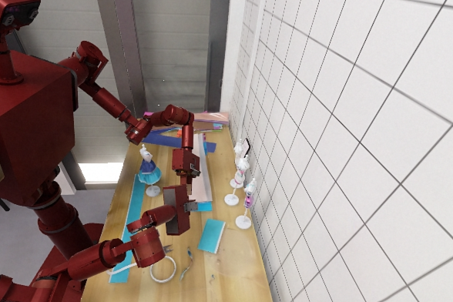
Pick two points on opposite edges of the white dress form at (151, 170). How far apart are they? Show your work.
True span ≈ 9.1 cm
Opposite edges: (139, 169), (161, 171)
Apparent span = √((161 - 139)² + (171 - 169)²) = 22 px
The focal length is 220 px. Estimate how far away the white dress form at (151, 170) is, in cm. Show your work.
Depth = focal length · true span / apparent span = 220 · 9.1 / 22 = 91.0 cm
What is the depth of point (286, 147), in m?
0.685
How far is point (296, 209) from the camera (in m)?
0.623
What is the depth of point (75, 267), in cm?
51.5
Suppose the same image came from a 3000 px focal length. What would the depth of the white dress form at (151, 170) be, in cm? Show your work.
Depth = focal length · true span / apparent span = 3000 · 9.1 / 22 = 1240.9 cm
